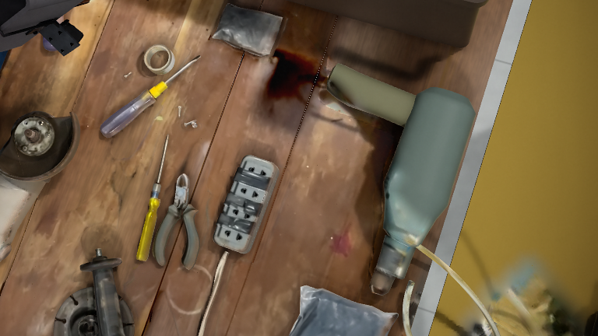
From this photo, how wide is the grey power strip seen at 254,204? I need it in mm. Just the number.
Answer:
55
Could a parallel gripper set to 100 millimeters close around the silvery-grey plastic bag seen at 251,25? Yes or no?
Answer:
Yes
Along whichever side is longest, how long is the grey power strip seen at 254,204? I need it in mm. Just the number.
Answer:
125
depth of the grey power strip seen at 254,204
I need it in mm. Just the number.
Answer:
1028
Looking at this picture, how long is the silvery-grey plastic bag seen at 251,25? I need it in mm. Just the number.
Answer:
86
